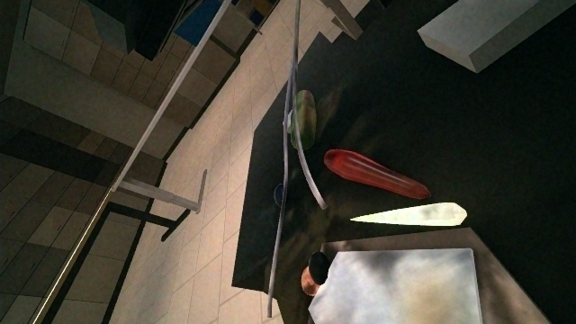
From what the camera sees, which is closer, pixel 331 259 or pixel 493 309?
pixel 493 309

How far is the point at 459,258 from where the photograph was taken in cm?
17.6

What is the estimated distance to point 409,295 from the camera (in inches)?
7.49

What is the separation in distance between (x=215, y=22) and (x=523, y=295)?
1473mm

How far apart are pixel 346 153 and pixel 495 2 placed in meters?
0.219

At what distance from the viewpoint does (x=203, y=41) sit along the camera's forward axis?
1.289 meters

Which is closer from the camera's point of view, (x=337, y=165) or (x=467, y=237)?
(x=467, y=237)

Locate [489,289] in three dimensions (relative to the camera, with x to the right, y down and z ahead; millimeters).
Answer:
(141, 89, 162)

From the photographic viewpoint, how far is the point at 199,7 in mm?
1375

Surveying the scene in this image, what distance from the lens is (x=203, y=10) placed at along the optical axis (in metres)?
1.388

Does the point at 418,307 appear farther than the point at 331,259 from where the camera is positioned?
No

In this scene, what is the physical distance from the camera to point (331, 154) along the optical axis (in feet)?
1.046

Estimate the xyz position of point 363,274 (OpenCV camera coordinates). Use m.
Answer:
(0.074, 0.111, 0.226)

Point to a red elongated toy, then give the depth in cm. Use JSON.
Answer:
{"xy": [340, 166], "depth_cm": 29.9}

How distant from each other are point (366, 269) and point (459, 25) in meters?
0.289

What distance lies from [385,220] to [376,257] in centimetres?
3.7

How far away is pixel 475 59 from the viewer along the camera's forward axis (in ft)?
0.797

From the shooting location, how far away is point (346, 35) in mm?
1571
